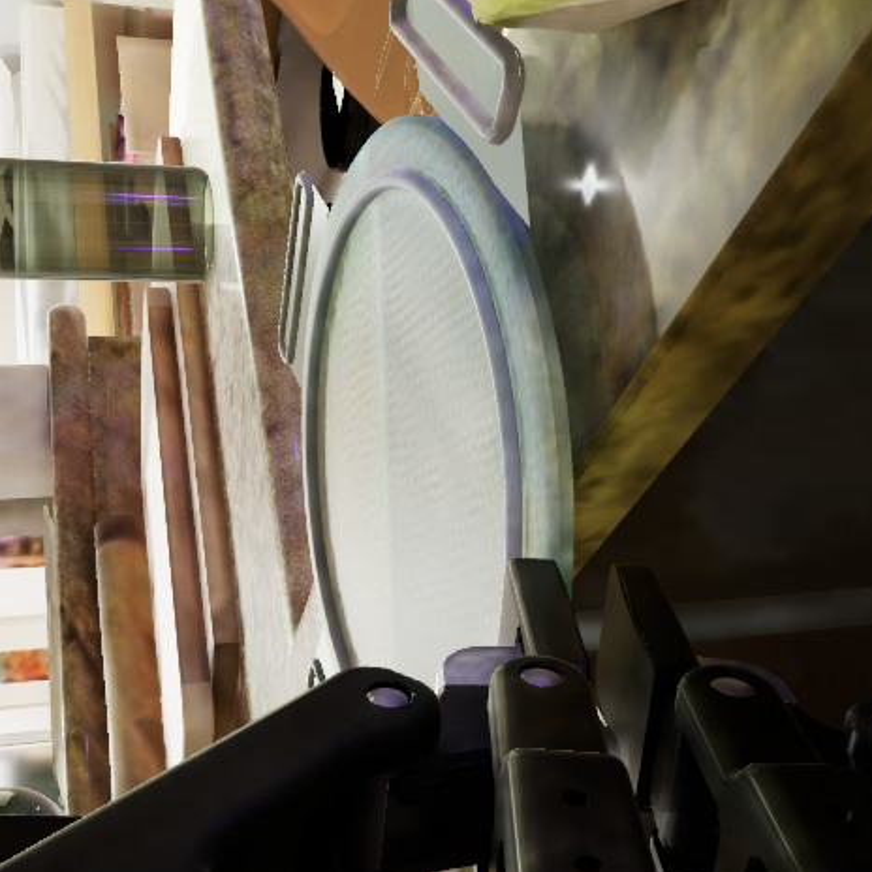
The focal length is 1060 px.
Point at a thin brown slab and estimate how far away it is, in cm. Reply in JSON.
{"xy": [186, 686], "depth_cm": 62.7}
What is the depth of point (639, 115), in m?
0.152
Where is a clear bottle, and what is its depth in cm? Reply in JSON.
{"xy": [14, 239], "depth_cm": 59.4}
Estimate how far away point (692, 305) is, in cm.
14.3
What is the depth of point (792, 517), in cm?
22.1
